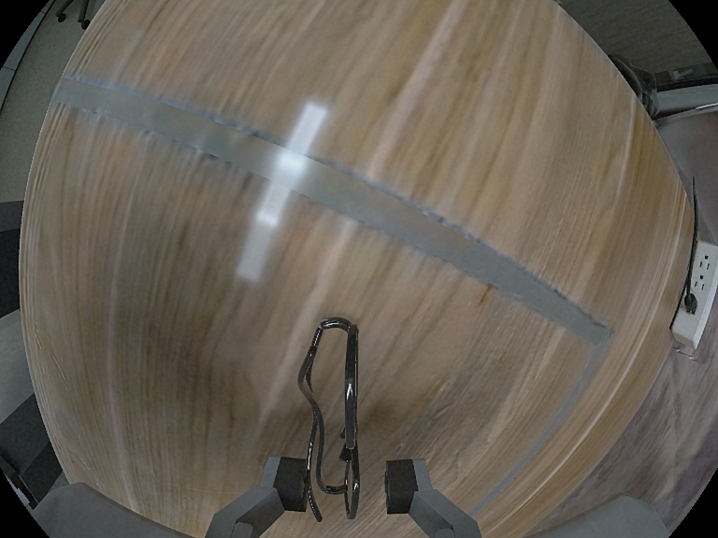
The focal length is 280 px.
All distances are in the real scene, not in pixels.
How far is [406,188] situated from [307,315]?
0.250 feet

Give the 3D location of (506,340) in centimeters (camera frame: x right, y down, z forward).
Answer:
(9.1, 4.4, 15.5)

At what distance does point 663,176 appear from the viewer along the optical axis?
153mm

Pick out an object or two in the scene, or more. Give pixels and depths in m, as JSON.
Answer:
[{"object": "white power strip box", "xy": [673, 323], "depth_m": 0.204}, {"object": "folded glasses", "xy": [352, 460], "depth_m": 0.127}]

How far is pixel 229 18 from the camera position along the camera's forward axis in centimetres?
9.2

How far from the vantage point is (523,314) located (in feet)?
0.500

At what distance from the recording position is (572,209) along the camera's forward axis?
0.142 m

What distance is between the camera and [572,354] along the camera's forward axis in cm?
17.1

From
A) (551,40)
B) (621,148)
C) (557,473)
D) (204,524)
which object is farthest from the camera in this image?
(557,473)

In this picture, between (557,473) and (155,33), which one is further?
(557,473)

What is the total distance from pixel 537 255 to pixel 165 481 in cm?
32.7

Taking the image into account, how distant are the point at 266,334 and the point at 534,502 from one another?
1.402 ft

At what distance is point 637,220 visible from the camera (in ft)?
0.511

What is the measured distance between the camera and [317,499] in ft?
0.555

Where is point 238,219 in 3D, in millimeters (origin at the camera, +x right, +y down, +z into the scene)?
(-54, -23, 119)

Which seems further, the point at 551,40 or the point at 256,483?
the point at 256,483

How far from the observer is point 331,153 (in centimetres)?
11.8

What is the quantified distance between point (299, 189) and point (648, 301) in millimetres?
341
